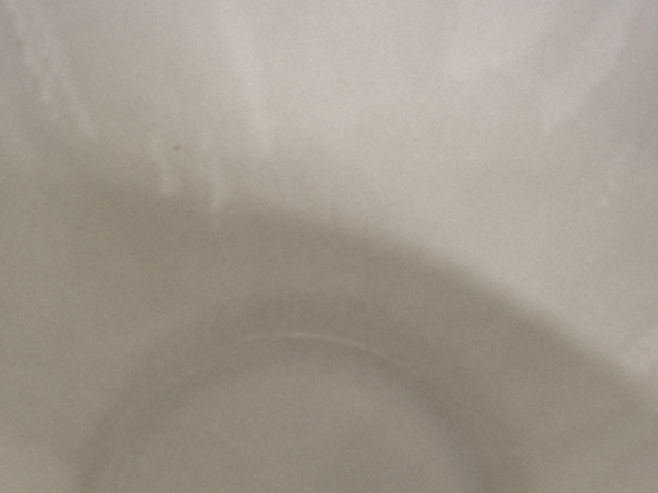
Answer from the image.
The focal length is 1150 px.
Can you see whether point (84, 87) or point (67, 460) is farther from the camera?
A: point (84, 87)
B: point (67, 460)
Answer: B
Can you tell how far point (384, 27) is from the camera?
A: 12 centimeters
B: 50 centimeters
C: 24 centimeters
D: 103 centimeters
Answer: A
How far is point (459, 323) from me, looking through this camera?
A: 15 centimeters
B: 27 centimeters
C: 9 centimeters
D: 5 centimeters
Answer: A
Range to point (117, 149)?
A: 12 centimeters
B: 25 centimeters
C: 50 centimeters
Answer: A
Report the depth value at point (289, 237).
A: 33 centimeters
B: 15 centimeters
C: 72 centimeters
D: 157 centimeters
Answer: B
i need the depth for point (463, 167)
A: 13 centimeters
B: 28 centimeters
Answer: A
